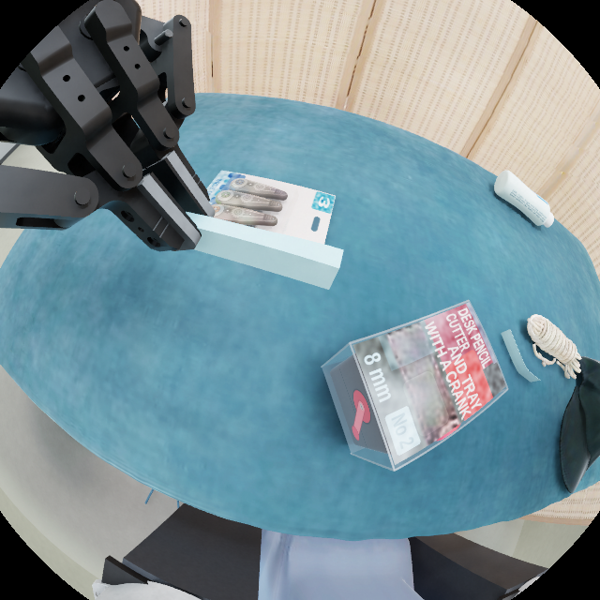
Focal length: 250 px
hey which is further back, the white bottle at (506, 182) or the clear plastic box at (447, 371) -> The white bottle
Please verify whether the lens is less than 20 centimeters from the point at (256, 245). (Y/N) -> Y
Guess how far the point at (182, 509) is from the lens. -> 27.2 centimeters
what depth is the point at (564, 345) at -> 22.4 centimeters
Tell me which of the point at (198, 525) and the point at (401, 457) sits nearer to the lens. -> The point at (401, 457)
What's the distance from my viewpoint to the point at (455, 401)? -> 13.6 centimeters
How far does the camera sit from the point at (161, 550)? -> 15.0 centimeters
